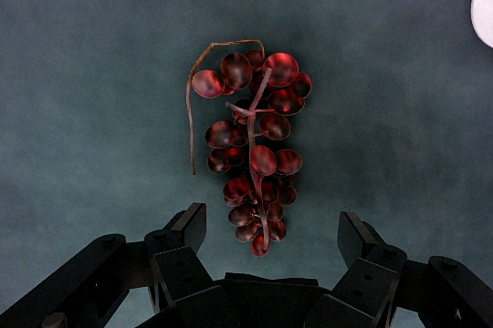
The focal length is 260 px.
1. What is the depth gap between the gripper fingertips and the spot at pixel 292,78, along the approach direction only?
About 16 millimetres, forward only.
2. Along the approach axis, how far is the spot at pixel 22,281 ahead of the jaws?
Approximately 83 millimetres.
3. How far is it, along the gripper's heading, from the fingertips to the spot at pixel 99,58?
Looks like 37 millimetres.
4. How much do the fingers need to go left or right to get in line with the spot at pixel 22,281?
Best guess: 268 millimetres left.
5. Work out how much the end effector should move sideways and vertically to point at the spot at pixel 292,78.
Go 11 millimetres right and 82 millimetres up.
6. What is the lateral distance, with direction, from the gripper tips to the spot at pixel 99,58?
Probably 119 millimetres left.
